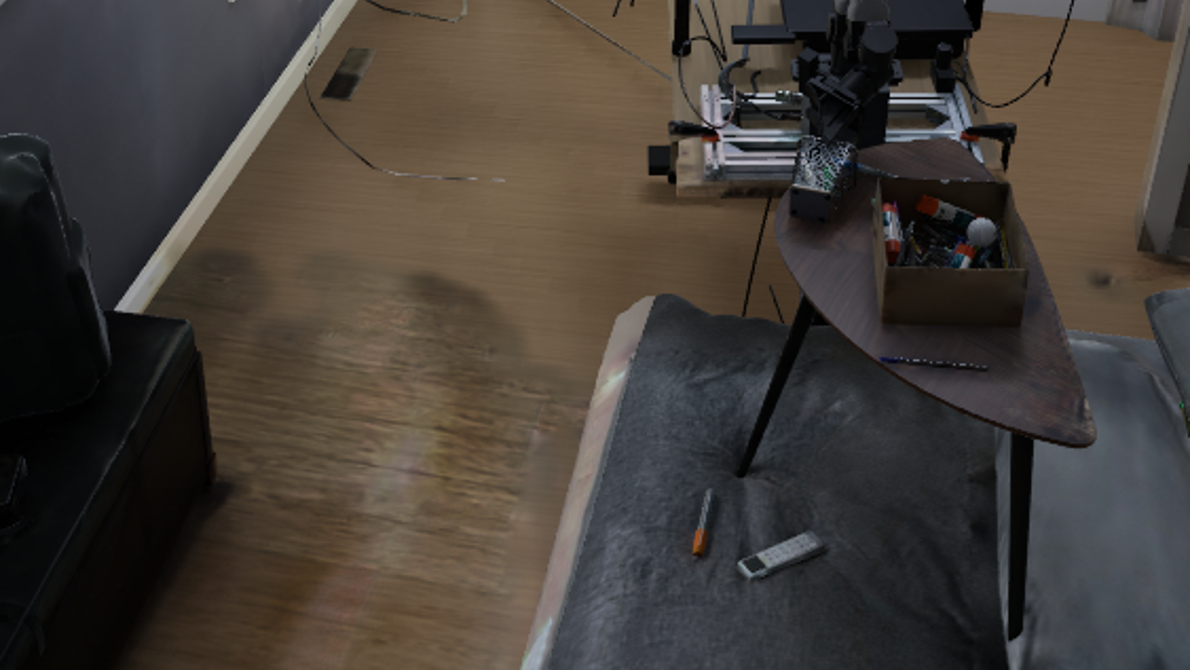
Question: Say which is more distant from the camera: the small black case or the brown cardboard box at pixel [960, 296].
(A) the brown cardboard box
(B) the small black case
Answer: (B)

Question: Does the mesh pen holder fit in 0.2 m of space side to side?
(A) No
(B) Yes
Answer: (B)

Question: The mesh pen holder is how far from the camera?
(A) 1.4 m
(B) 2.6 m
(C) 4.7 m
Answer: (B)

